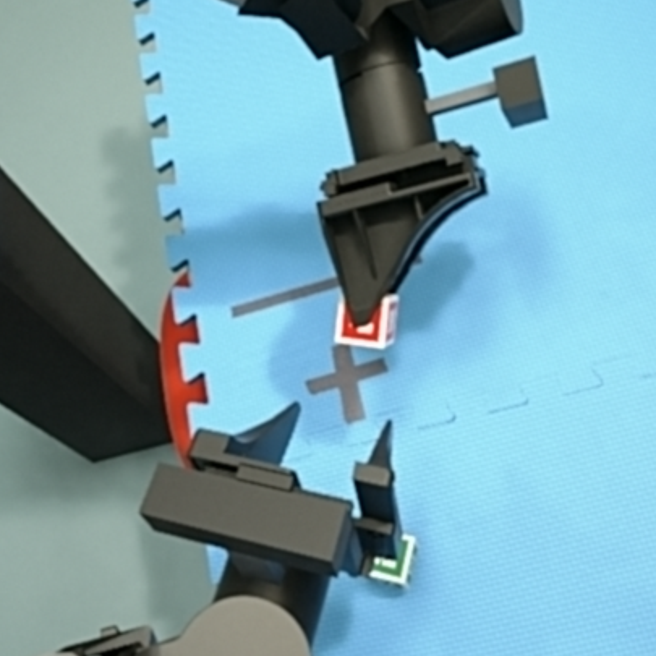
distance the surface at (225, 532) to the red cube at (376, 331): 22.3 centimetres
depth of the surface at (619, 2): 80.4 centimetres
Euclidean the surface at (300, 387)–the surface at (619, 2): 47.1 centimetres
the surface at (430, 603) camera depth: 61.5 centimetres
the surface at (501, 290) to the surface at (31, 191) straight line: 104.2 centimetres
farther of the surface at (225, 532) and the red cube at (376, 331): the red cube at (376, 331)
true distance the surface at (430, 603) to the surface at (272, 604): 28.6 centimetres
